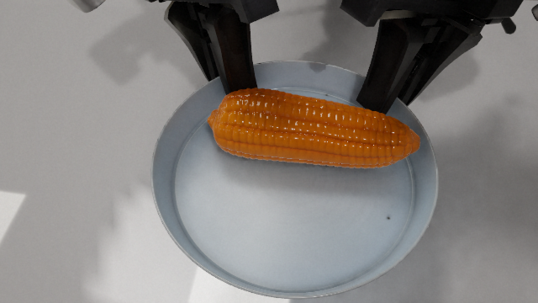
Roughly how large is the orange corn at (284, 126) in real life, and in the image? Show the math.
True size ≈ 13.5 cm
Edge pixels: (207, 118), (420, 141)
Size in pixels = √((420 - 207)² + (141 - 118)²) = 214 px
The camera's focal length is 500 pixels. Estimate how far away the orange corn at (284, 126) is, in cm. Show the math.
Distance = focal length × true size / size in pixels = 500 × 13.5 / 214 = 31.5 cm
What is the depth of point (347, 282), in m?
0.289
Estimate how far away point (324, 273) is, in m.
0.293
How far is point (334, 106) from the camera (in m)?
0.316
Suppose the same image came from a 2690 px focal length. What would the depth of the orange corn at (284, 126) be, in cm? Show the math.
Distance = focal length × true size / size in pixels = 2690 × 13.5 / 214 = 169.7 cm
